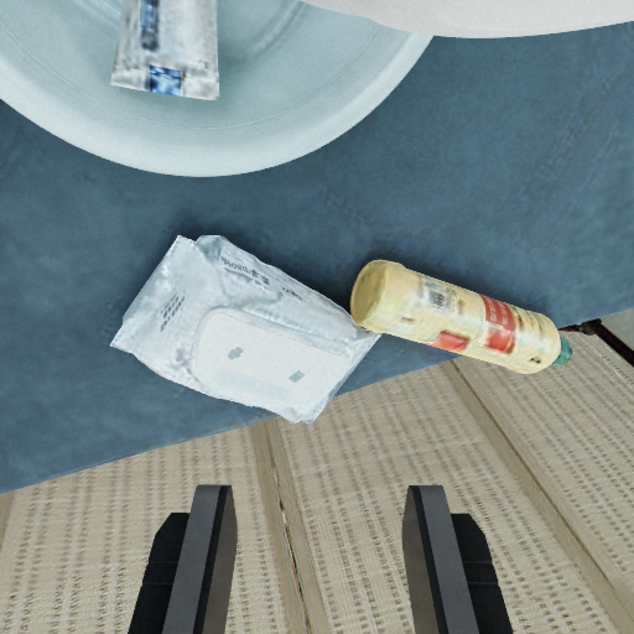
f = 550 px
The actual length of the wet wipes pack at (234, 330) is close to 17 cm.
At full length, the yellow bottle at (446, 311) measures close to 20 cm.
The physical width of the wet wipes pack at (234, 330) comes out to 11 cm.
The physical width of the yellow bottle at (446, 311) comes out to 5 cm.
The wet wipes pack at (234, 330) appears at a camera distance of 39 cm.
The camera sees the yellow bottle at (446, 311) at a depth of 44 cm.
